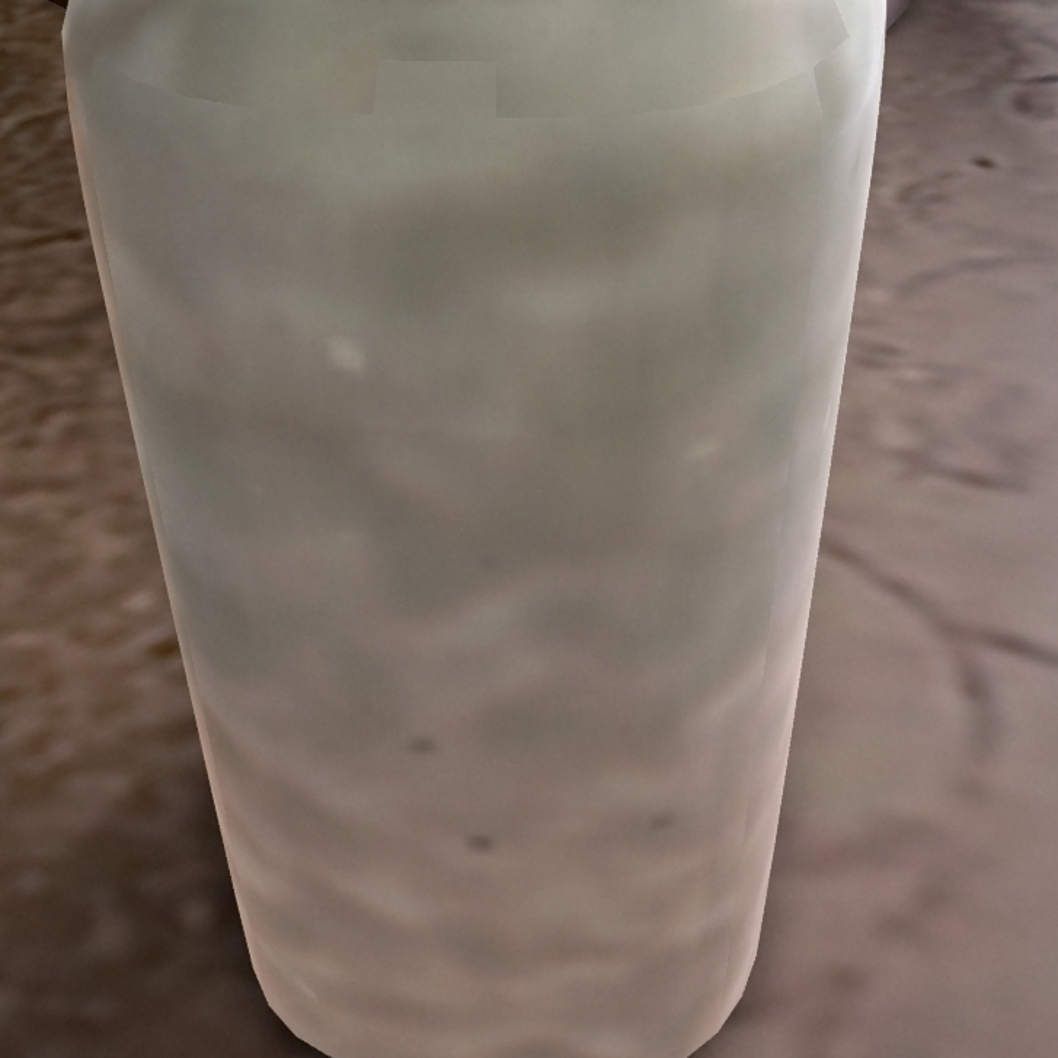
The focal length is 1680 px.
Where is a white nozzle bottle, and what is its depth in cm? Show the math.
Location: (558, 693)
Opposite edges: (157, 543), (819, 543)
Apparent size = 819 - 157 = 662 px
Physical size: about 2.3 cm
Depth = focal length * physical size / apparent size = 1680 * 2.3 / 662 = 5.8 cm
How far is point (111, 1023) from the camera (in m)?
0.08
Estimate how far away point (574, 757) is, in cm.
5.9
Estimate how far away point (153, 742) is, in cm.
9.4
